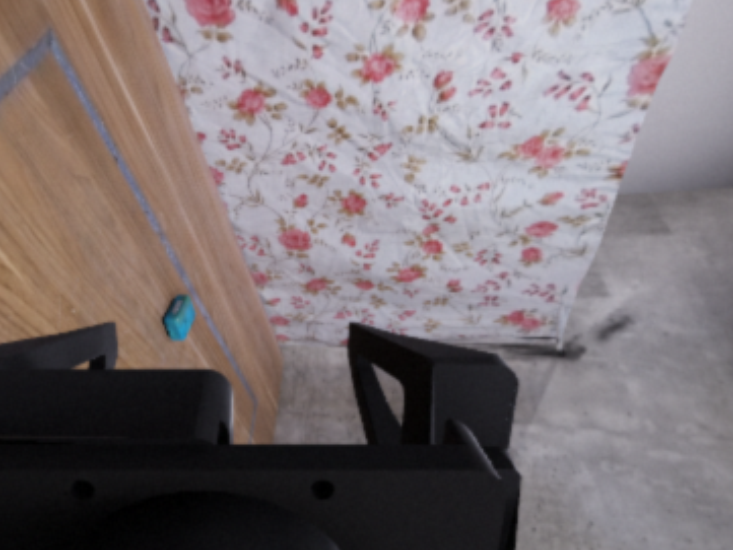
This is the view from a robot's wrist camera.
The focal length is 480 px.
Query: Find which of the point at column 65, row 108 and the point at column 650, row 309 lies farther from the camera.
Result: the point at column 650, row 309
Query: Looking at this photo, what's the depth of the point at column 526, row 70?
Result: 889 mm
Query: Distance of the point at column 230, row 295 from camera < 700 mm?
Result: no
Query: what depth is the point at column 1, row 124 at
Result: 404 mm
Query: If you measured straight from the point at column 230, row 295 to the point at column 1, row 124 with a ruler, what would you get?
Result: 731 mm
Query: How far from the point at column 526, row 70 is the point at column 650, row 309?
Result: 1099 mm
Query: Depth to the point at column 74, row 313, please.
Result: 532 mm
